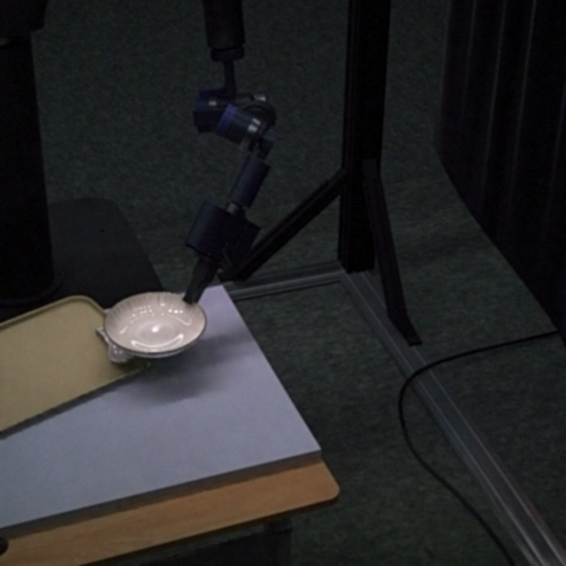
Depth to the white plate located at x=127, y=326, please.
about 254 cm

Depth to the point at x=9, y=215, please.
about 289 cm

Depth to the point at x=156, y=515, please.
about 227 cm

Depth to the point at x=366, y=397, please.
about 343 cm

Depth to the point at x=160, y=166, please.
about 430 cm

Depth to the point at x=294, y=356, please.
about 356 cm

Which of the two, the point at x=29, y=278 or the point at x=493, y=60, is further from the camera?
the point at x=493, y=60

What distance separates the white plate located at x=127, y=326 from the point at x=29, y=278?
about 52 cm

